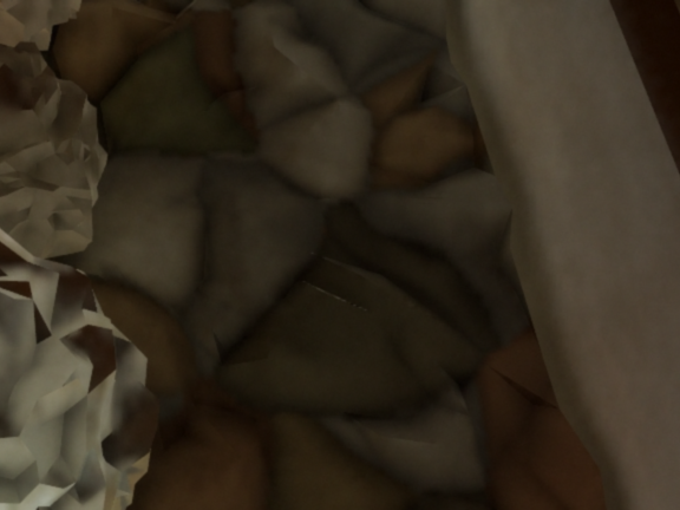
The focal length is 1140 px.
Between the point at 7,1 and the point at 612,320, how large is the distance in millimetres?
163

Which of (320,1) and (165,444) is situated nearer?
(165,444)

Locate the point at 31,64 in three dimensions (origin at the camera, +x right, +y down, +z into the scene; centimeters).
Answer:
(-6.9, -4.3, 25.6)

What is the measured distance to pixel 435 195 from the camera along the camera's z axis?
0.993ft

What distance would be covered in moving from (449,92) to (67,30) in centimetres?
10.8

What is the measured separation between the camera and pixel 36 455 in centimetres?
19.7

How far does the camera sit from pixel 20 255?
22.0cm

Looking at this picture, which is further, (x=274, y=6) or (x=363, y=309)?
(x=274, y=6)

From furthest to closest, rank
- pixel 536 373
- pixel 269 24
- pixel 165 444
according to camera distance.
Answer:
pixel 269 24
pixel 536 373
pixel 165 444

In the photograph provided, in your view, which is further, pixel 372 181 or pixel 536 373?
pixel 372 181

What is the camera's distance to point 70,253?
0.28 meters

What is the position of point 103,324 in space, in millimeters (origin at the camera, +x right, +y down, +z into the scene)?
(-44, 13, 215)

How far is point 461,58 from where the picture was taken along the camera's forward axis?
1.133 feet

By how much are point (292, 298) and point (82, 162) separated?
0.201ft

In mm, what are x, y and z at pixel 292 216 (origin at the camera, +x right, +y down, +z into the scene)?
(-12, -10, 295)

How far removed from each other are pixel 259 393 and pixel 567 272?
0.270 feet

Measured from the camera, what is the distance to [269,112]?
31.3 cm

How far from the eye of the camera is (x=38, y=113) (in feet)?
0.81

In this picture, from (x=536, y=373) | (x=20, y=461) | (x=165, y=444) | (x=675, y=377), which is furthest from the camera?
(x=536, y=373)

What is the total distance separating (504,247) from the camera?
0.30 m

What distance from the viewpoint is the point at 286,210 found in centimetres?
29.5

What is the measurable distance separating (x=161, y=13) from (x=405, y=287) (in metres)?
0.11

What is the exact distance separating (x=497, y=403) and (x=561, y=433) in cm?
1.7
